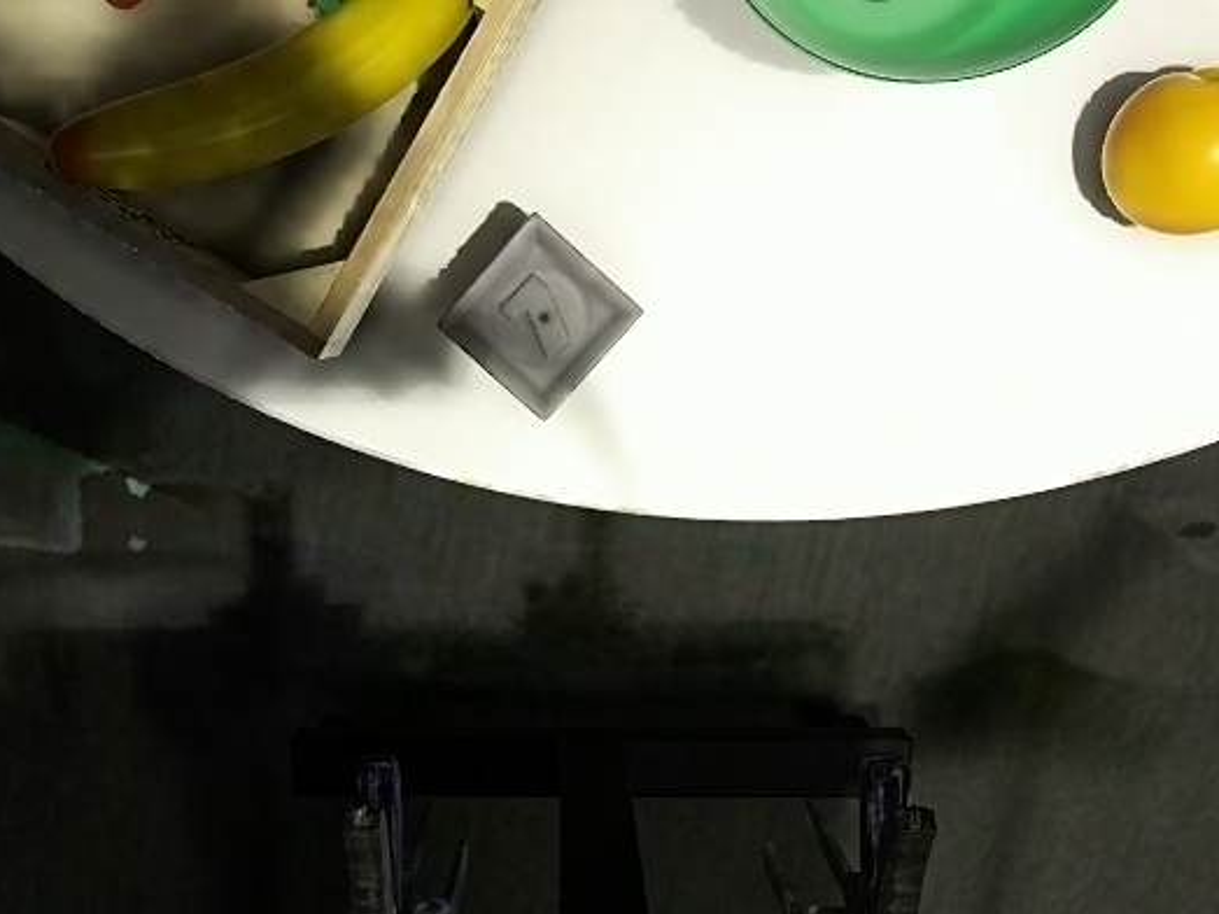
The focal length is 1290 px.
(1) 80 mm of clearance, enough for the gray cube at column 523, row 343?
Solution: Yes.
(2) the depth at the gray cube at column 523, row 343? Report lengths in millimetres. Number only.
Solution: 477
